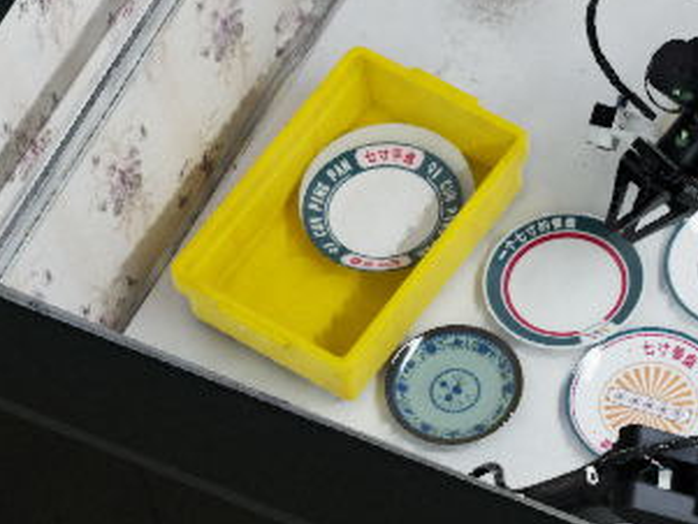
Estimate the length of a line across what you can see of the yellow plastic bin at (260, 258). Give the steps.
Physical size ≈ 37.5 cm
Edges: (251, 347), (454, 88)
Size in the image = √((454 - 251)² + (347 - 88)²) = 329 px
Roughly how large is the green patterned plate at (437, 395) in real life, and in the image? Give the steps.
Physical size ≈ 15.3 cm
Edges: (384, 384), (523, 384)
Size in the image = 523 - 384 = 139 px
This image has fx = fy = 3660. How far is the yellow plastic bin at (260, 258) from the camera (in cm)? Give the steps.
Depth = focal length · physical size / size in the image = 3660 · 37.5 / 329 = 417.2 cm
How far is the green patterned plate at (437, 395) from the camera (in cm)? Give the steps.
Depth = focal length · physical size / size in the image = 3660 · 15.3 / 139 = 402.9 cm
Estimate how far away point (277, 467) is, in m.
3.044
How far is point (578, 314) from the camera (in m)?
4.075
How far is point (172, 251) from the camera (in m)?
4.184
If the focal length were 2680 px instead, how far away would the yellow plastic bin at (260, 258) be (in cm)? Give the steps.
Depth = focal length · physical size / size in the image = 2680 · 37.5 / 329 = 305.5 cm
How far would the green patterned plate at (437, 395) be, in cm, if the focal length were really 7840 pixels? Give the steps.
Depth = focal length · physical size / size in the image = 7840 · 15.3 / 139 = 863.0 cm
